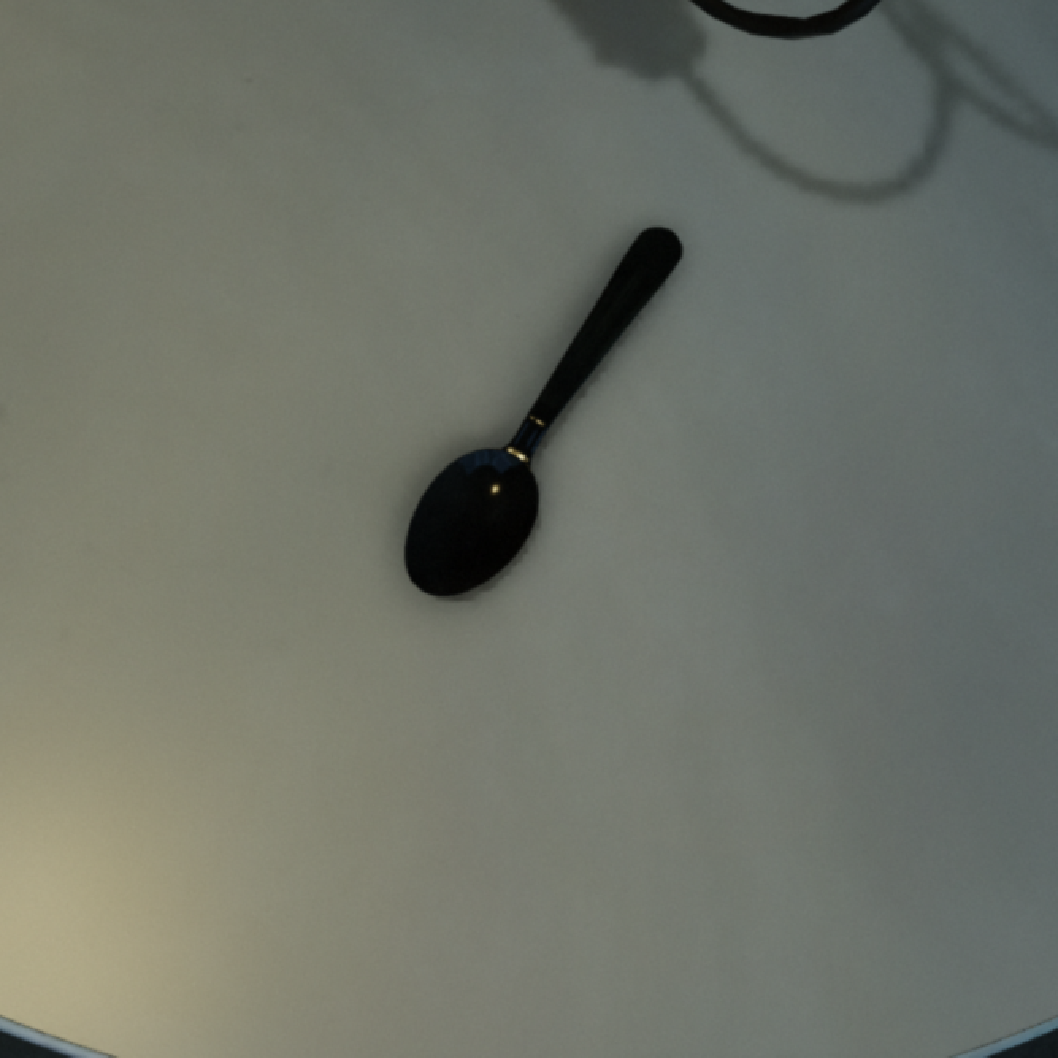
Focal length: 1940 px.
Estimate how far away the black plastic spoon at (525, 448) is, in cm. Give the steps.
Physical span ~ 15.4 cm
Edge pixels: (420, 589), (680, 242)
Span in pixels = sqrt((680 - 420)**2 + (589 - 242)**2) = 434 px
Depth = focal length * physical span / span in pixels = 1940 * 15.4 / 434 = 68.8 cm
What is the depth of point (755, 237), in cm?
68.5
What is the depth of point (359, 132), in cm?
67.4
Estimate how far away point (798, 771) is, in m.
0.64
